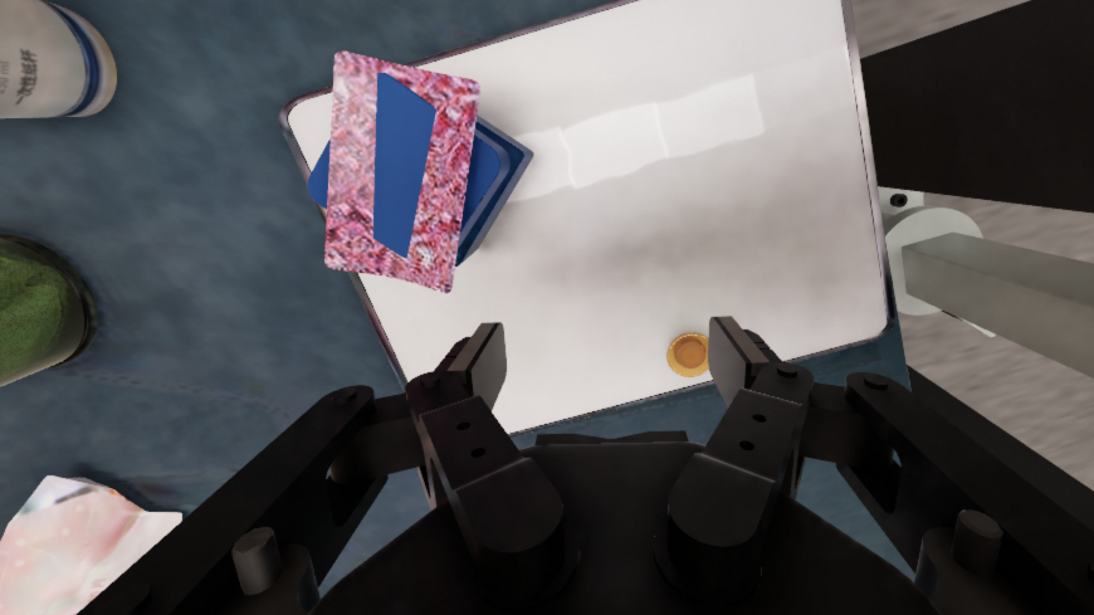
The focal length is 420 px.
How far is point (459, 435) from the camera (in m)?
0.08
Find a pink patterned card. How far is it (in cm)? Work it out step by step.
Location: (352, 249)
Opposite edges: (378, 275), (408, 66)
Span in pixels = √((408 − 378)² + (275 − 66)²) = 211 px
True span ≈ 8.8 cm
Depth = focal length × true span ÷ span in pixels = 420 × 8.8 ÷ 211 = 17.5 cm
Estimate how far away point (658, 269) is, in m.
0.25
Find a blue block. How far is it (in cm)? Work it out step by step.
Location: (406, 126)
Opposite edges: (401, 256), (406, 87)
Span in pixels = √((406 − 401)² + (256 − 87)²) = 169 px
True span ≈ 6.9 cm
Depth = focal length × true span ÷ span in pixels = 420 × 6.9 ÷ 169 = 17.1 cm
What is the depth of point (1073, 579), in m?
0.05
